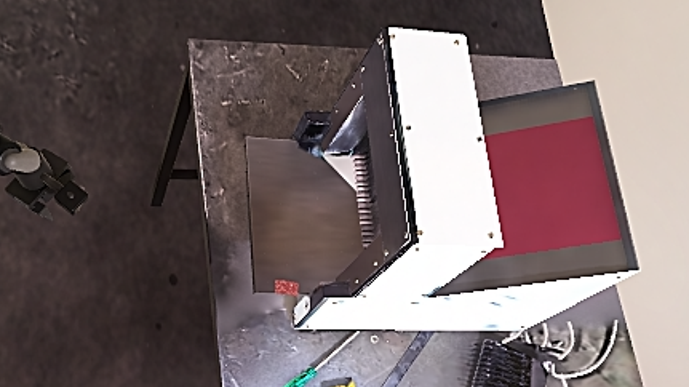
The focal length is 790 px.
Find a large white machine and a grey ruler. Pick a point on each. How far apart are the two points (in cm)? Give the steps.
Large white machine: pixel (497, 176), depth ≈ 150.0 cm
Grey ruler: pixel (394, 378), depth ≈ 159.6 cm
Gap across the image ≈ 43.5 cm
Depth gap = 159.6 - 150.0 = 9.6 cm
Straight-line distance = √(gap across the image² + depth gap²) = √(43.5² + 9.6²) = 44.5 cm
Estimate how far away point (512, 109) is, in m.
1.533
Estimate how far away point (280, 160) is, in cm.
154.4
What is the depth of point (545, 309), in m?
1.560
